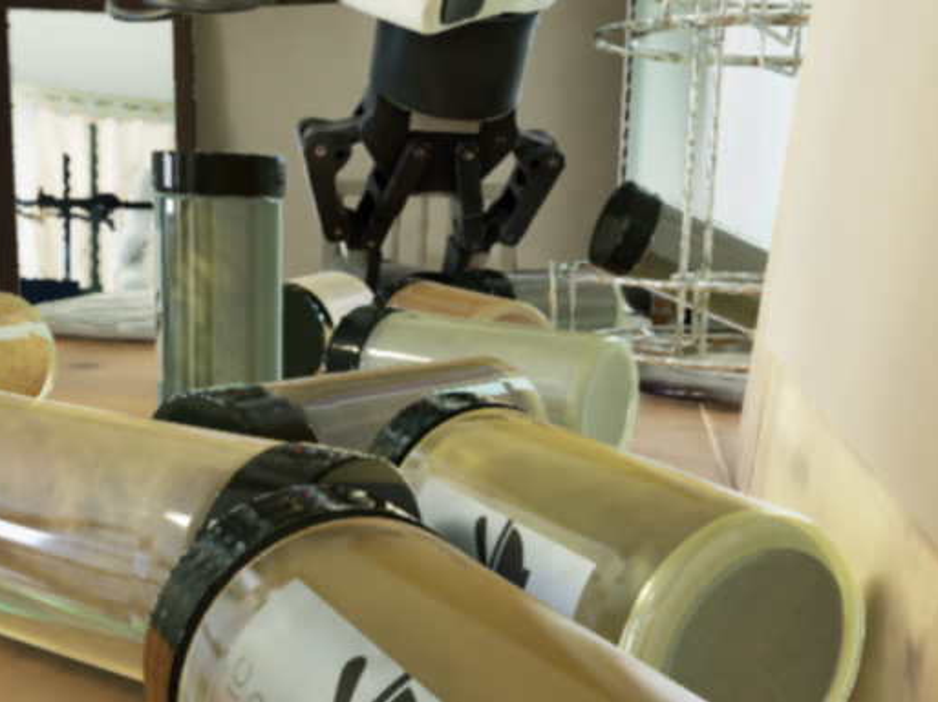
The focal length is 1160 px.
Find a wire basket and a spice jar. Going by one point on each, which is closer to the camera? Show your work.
Wire basket: pixel (701, 377), depth ≈ 49.5 cm
Spice jar: pixel (52, 562), depth ≈ 17.9 cm
Compare the depths: 17.9 < 49.5
Closer to the camera: spice jar
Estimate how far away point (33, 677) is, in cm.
19.5
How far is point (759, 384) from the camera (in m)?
0.323
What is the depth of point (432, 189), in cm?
60.0
